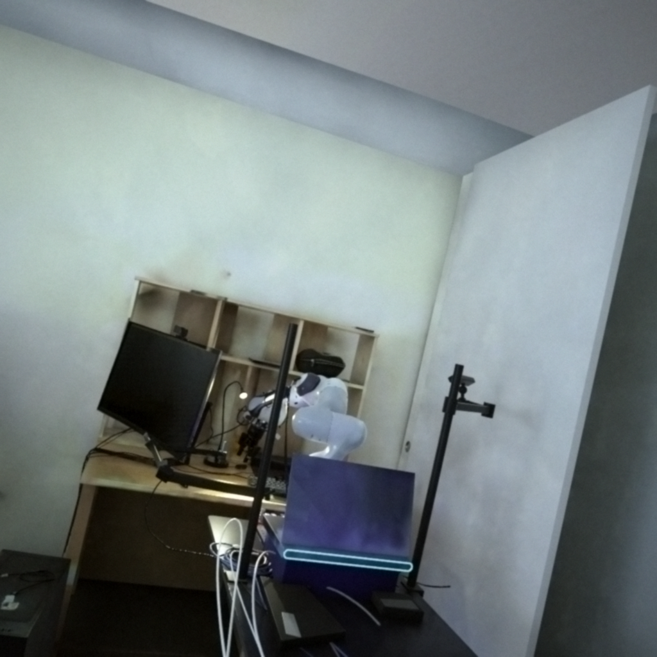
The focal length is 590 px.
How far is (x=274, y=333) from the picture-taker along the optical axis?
313.1 centimetres

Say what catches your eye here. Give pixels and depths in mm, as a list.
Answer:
- black curved monitor (179, 379): 2374 mm
- flat black box (280, 593): 1537 mm

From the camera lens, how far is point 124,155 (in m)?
2.94

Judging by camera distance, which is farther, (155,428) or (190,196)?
(190,196)

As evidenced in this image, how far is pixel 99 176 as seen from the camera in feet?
9.54

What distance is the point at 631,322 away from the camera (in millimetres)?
2741

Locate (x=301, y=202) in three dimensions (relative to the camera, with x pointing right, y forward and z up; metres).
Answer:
(-0.146, 3.195, 0.677)

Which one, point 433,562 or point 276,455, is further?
point 276,455

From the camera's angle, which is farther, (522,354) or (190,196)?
(190,196)

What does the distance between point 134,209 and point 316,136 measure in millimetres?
1033

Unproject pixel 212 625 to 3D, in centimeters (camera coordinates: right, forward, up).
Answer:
(-55.0, 280.8, -140.1)

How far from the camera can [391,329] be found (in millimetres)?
3365

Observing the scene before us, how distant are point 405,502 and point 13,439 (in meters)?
2.04

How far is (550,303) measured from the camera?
2316 mm

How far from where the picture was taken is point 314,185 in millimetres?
3212

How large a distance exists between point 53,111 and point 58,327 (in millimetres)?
1034

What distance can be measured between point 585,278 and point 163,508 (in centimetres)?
218.9

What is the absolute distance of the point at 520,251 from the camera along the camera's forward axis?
2604 millimetres
